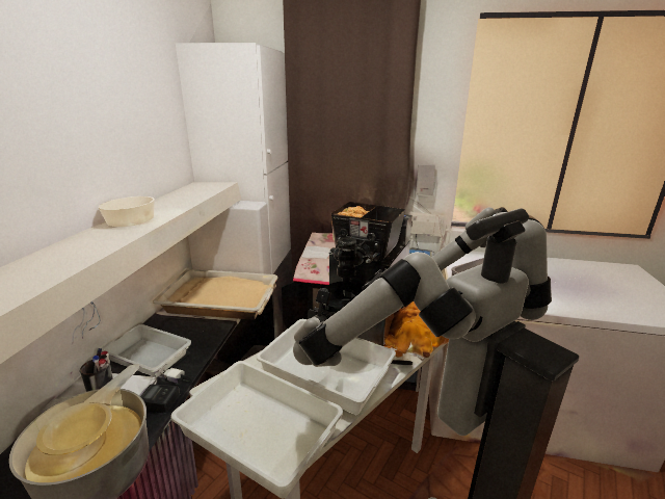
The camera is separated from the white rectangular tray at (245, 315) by 176 cm.
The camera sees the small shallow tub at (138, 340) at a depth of 162 cm.
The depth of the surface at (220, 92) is 188 cm.
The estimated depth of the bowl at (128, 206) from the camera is 151 cm.
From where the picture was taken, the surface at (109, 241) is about 125 cm away.
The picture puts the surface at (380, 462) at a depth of 192 cm.
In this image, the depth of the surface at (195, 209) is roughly 162 cm.
